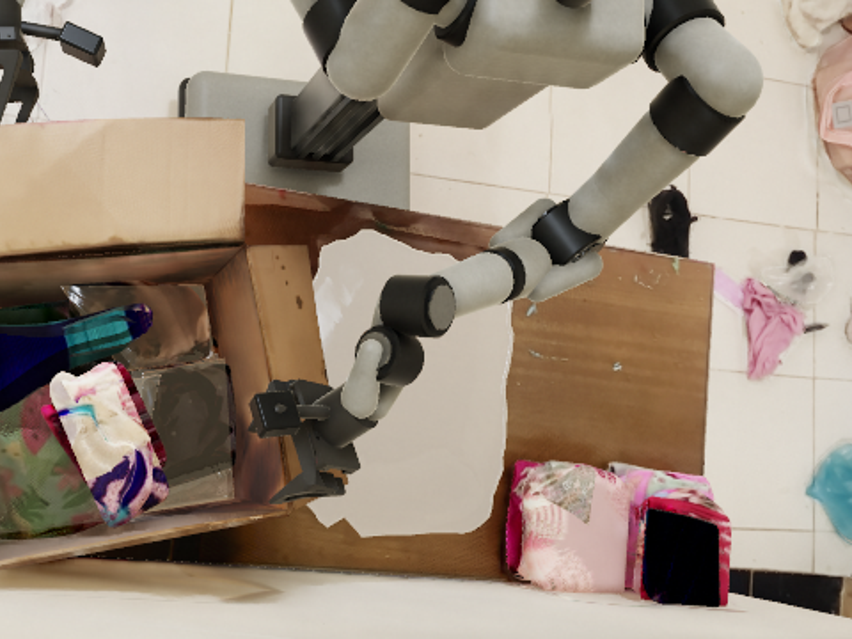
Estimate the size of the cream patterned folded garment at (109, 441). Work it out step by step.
Physical span ≈ 17.2 cm
Opposite edges: (81, 374), (141, 514)
Apparent span = √((141 − 81)² + (514 − 374)²) = 152 px
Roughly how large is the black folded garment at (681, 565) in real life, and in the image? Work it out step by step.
Physical span ≈ 13.5 cm
Opposite edges: (681, 514), (681, 605)
Apparent span = 605 − 514 = 91 px
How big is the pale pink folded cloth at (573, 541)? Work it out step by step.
Physical span ≈ 19.9 cm
Opposite edges: (571, 592), (577, 463)
Apparent span = √((577 − 571)² + (592 − 463)²) = 129 px
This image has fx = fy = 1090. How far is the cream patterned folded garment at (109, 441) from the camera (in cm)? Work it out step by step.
Distance = focal length × physical span ÷ apparent span = 1090 × 17.2 ÷ 152 = 123.3 cm
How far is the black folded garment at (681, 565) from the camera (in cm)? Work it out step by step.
Distance = focal length × physical span ÷ apparent span = 1090 × 13.5 ÷ 91 = 161.7 cm
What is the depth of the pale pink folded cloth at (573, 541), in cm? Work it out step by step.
Distance = focal length × physical span ÷ apparent span = 1090 × 19.9 ÷ 129 = 168.1 cm
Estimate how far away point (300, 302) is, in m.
1.331
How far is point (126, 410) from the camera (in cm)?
124.6
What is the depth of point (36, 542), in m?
1.262
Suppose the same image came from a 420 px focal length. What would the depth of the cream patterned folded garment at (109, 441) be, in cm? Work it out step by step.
Distance = focal length × physical span ÷ apparent span = 420 × 17.2 ÷ 152 = 47.5 cm
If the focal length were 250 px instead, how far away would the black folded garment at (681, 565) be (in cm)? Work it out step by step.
Distance = focal length × physical span ÷ apparent span = 250 × 13.5 ÷ 91 = 37.1 cm
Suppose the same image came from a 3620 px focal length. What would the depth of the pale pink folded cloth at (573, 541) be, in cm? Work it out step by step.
Distance = focal length × physical span ÷ apparent span = 3620 × 19.9 ÷ 129 = 558.4 cm
